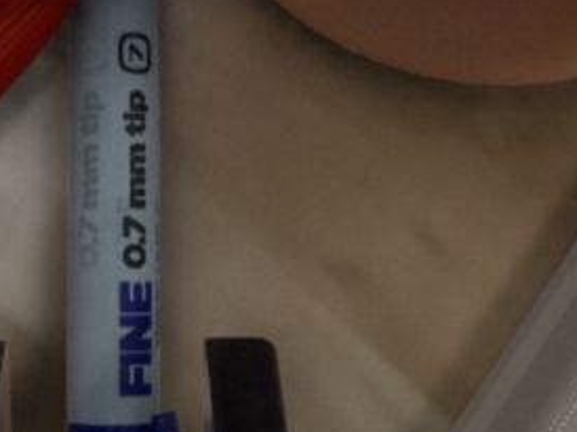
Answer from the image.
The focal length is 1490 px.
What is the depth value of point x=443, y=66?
approx. 0.164 m

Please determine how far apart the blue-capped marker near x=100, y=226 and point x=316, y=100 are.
approx. 0.032 m

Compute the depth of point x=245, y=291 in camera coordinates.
approx. 0.177 m

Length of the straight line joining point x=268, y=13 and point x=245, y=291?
approx. 0.033 m

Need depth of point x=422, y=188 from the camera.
approx. 0.179 m

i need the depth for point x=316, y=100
approx. 0.178 m

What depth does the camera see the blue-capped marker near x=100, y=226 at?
approx. 0.164 m

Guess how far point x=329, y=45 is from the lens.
approx. 0.179 m

